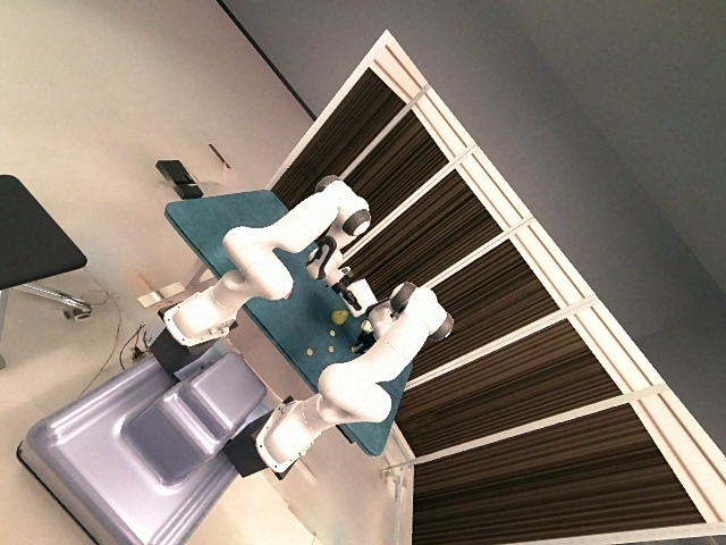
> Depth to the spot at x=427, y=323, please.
907 mm
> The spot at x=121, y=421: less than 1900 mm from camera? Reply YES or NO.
YES
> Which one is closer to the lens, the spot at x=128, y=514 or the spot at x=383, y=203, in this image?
The spot at x=128, y=514
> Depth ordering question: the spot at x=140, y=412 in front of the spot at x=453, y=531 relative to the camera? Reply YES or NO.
YES
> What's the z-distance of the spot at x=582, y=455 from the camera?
1352 mm
